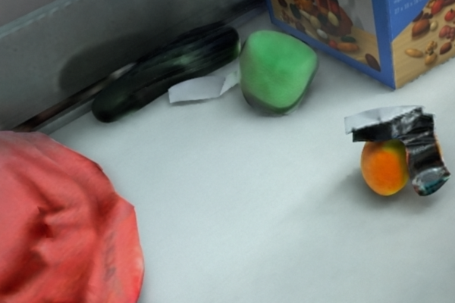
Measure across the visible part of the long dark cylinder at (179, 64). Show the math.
Physical span: about 16.4 cm
Edge pixels: (91, 110), (238, 34)
Span in pixels = sqrt((238 - 91)^2 + (110 - 34)^2) = 165 px
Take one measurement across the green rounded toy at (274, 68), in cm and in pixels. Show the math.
Physical span: about 6.9 cm
Edge pixels: (254, 108), (291, 36)
Span in pixels = sqrt((291 - 254)^2 + (108 - 36)^2) = 81 px
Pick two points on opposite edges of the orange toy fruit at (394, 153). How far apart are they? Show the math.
Physical span: about 5.2 cm
Edge pixels: (360, 162), (438, 142)
Span in pixels = sqrt((438 - 360)^2 + (162 - 142)^2) = 81 px
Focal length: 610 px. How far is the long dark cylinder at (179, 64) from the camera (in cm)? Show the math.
Depth = focal length * physical span / span in pixels = 610 * 16.4 / 165 = 60.6 cm
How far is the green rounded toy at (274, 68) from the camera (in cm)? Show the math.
Depth = focal length * physical span / span in pixels = 610 * 6.9 / 81 = 52.0 cm
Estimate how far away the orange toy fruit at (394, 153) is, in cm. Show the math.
Depth = focal length * physical span / span in pixels = 610 * 5.2 / 81 = 39.2 cm
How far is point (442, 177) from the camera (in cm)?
38.9
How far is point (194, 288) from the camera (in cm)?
39.6
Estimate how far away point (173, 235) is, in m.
0.438
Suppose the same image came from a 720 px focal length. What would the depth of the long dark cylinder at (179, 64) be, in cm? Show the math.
Depth = focal length * physical span / span in pixels = 720 * 16.4 / 165 = 71.6 cm
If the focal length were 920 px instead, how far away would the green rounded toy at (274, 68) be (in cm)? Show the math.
Depth = focal length * physical span / span in pixels = 920 * 6.9 / 81 = 78.4 cm
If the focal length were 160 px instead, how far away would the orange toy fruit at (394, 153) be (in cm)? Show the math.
Depth = focal length * physical span / span in pixels = 160 * 5.2 / 81 = 10.3 cm
